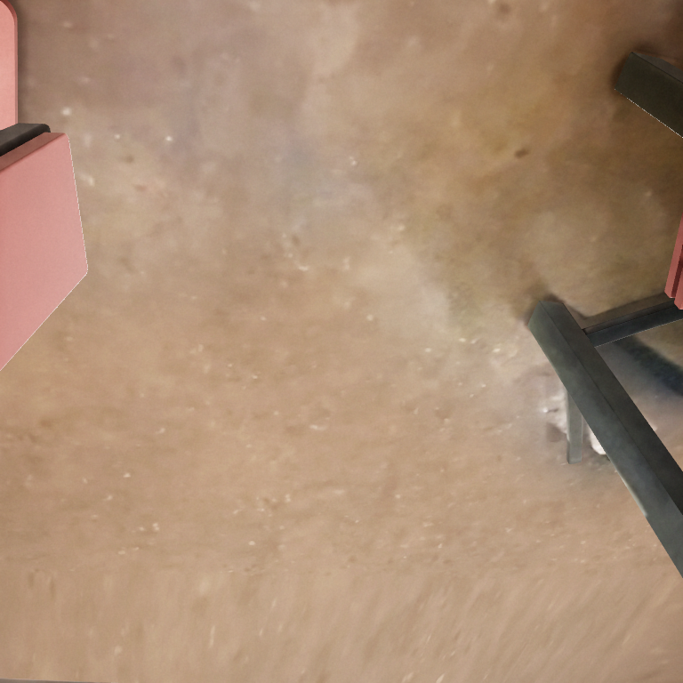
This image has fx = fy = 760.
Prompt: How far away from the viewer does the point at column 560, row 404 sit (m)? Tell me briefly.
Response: Close to 1.58m.

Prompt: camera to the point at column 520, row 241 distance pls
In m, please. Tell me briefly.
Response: The point at column 520, row 241 sits about 1.32m away.

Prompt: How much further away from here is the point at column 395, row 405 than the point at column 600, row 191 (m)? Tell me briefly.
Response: The point at column 395, row 405 is 0.22m farther back.

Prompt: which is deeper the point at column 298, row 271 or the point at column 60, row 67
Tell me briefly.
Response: The point at column 298, row 271, by depth.

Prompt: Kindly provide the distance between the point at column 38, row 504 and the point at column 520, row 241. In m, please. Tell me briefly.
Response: 1.06m or so.

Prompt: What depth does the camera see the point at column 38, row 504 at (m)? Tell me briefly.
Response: That's 1.51m.

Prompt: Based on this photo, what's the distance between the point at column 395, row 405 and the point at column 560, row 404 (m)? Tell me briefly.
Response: The distance is about 0.36m.

